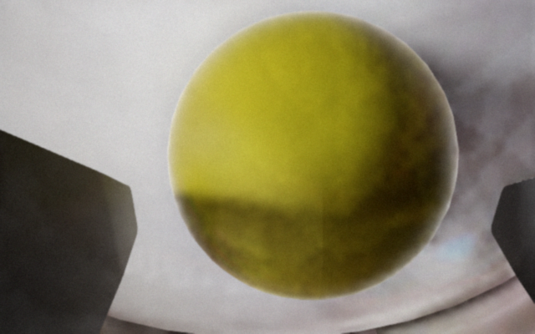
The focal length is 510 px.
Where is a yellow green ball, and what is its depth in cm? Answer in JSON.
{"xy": [290, 144], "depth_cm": 8.3}
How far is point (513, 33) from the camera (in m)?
0.128
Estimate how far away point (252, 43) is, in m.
0.094
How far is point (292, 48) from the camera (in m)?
0.089
